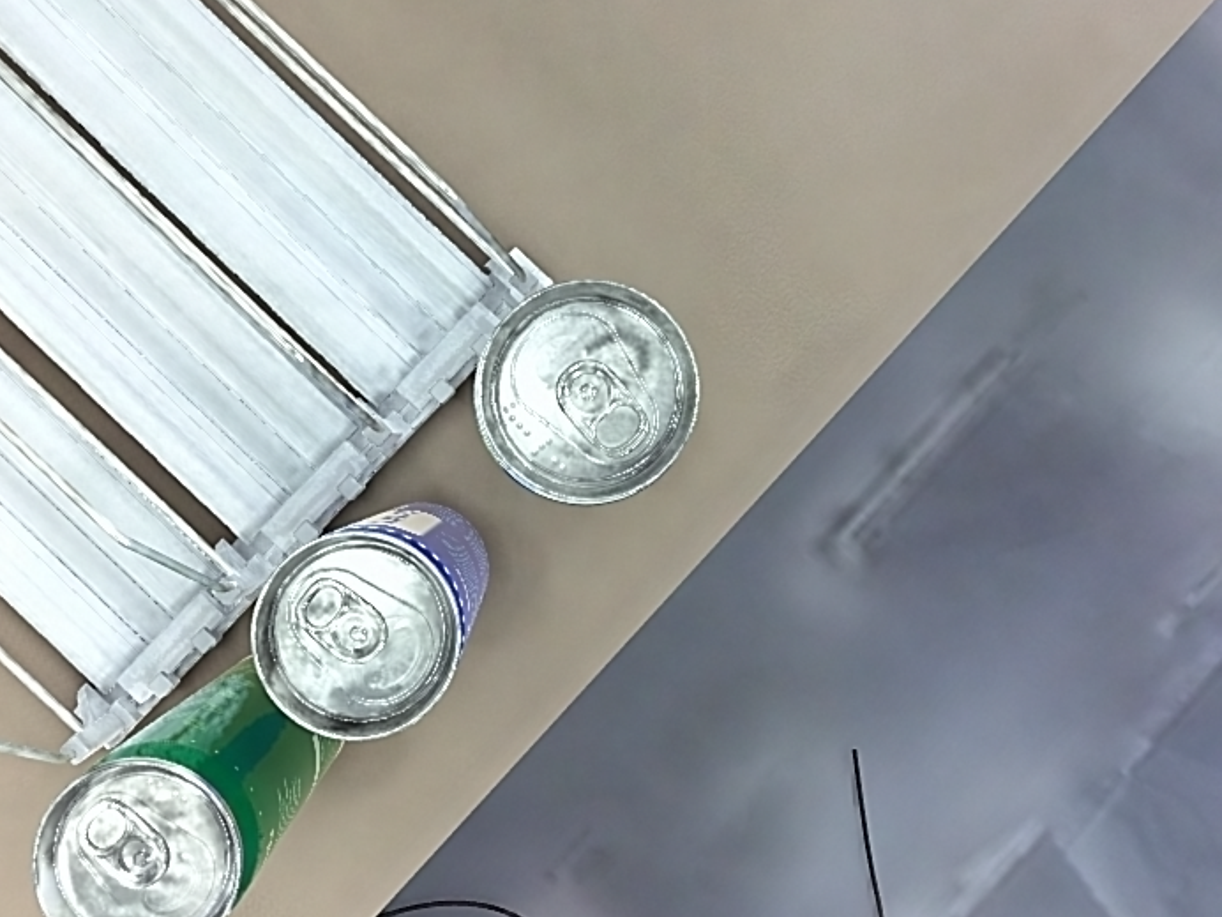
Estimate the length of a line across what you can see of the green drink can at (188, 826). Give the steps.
Physical size ≈ 4.9 cm
Edges: (108, 752), (250, 884)
Apparent size = √((250 − 108)² + (884 − 752)²) = 194 px
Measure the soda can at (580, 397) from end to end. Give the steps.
Physical size ≈ 5.5 cm
Edges: (506, 472), (667, 311)
Apparent size = √((667 − 506)² + (472 − 311)²) = 228 px
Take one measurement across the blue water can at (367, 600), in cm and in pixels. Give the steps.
Physical size ≈ 5.1 cm
Edges: (340, 528), (413, 722)
Apparent size = √((413 − 340)² + (722 − 528)²) = 207 px
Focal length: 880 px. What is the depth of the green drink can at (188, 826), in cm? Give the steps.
Depth = focal length × physical size ÷ apparent size = 880 × 4.9 ÷ 194 = 22.2 cm
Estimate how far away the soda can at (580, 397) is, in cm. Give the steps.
Depth = focal length × physical size ÷ apparent size = 880 × 5.5 ÷ 228 = 21.2 cm
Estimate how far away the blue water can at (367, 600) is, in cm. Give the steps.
Depth = focal length × physical size ÷ apparent size = 880 × 5.1 ÷ 207 = 21.7 cm
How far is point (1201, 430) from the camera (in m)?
1.255
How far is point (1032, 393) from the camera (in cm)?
125.3
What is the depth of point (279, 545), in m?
0.335
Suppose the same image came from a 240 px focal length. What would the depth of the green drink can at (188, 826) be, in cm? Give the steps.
Depth = focal length × physical size ÷ apparent size = 240 × 4.9 ÷ 194 = 6.1 cm
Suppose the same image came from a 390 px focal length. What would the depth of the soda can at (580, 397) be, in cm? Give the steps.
Depth = focal length × physical size ÷ apparent size = 390 × 5.5 ÷ 228 = 9.4 cm
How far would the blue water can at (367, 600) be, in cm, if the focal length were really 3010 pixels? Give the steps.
Depth = focal length × physical size ÷ apparent size = 3010 × 5.1 ÷ 207 = 74.2 cm
